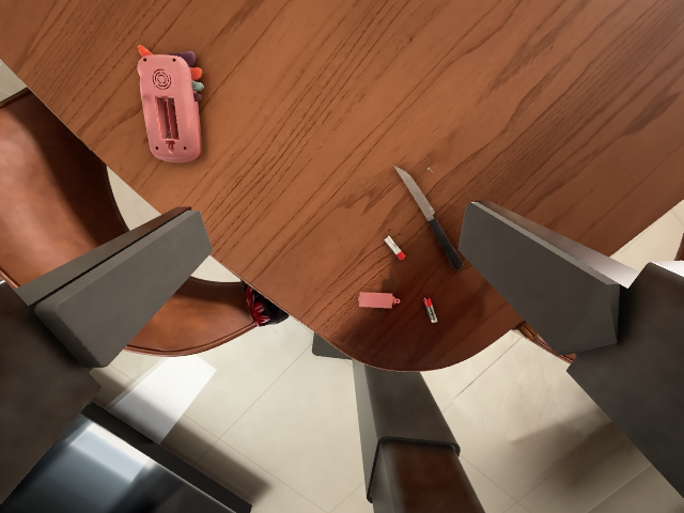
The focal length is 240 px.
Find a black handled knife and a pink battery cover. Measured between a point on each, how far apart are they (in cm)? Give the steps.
Black handled knife: at (422, 203), depth ≈ 36.2 cm
Pink battery cover: at (363, 297), depth ≈ 38.8 cm
Difference across the image ≈ 17.3 cm
Depth difference = 38.8 − 36.2 = 2.6 cm
Straight-line distance = √(difference across the image² + depth difference²) = √(17.3² + 2.6²) = 17.5 cm
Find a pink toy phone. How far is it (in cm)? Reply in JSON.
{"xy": [166, 111], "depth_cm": 32.3}
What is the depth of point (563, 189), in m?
0.368
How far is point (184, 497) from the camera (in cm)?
121.6
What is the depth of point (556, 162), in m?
0.360
